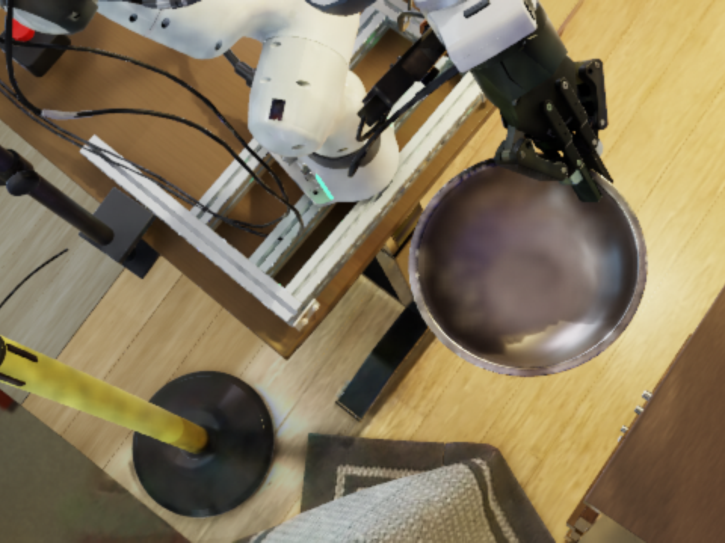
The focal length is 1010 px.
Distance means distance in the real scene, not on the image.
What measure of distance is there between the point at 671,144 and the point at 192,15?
158.3 cm

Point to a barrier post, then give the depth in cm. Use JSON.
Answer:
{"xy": [178, 457], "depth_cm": 235.4}

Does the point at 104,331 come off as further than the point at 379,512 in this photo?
Yes

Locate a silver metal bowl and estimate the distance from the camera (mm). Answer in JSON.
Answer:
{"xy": [529, 281], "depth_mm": 911}

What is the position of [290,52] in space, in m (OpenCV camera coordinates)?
(-0.086, -0.263, 1.207)

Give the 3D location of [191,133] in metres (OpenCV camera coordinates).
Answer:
(-0.287, -0.231, 1.693)

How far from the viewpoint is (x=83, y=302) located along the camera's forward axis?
2.58 m

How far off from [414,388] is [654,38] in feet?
3.48

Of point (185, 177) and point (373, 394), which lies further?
point (373, 394)

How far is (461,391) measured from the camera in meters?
2.34

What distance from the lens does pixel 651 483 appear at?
0.80 meters

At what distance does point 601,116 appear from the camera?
843 mm

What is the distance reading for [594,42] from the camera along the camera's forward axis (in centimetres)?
253.7

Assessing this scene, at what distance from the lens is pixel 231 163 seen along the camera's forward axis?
162.1 centimetres

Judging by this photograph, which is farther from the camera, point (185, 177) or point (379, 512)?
point (379, 512)

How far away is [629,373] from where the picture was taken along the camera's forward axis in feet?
7.50

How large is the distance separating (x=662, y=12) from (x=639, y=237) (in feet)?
6.18

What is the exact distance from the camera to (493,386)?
2.33m

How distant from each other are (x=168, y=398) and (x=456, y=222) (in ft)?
5.40
